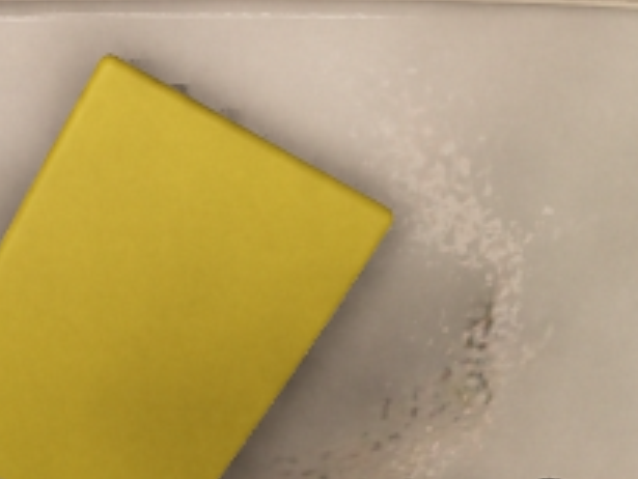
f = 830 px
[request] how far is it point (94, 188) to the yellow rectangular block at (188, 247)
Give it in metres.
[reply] Approx. 0.023 metres
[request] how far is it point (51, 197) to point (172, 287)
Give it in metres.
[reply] Approx. 0.031 metres
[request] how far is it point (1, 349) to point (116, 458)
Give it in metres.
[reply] Approx. 0.037 metres
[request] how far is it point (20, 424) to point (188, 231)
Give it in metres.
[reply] Approx. 0.059 metres
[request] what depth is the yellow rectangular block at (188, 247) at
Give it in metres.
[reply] Approx. 0.166 metres
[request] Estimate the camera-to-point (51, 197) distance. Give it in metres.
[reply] Approx. 0.155 metres
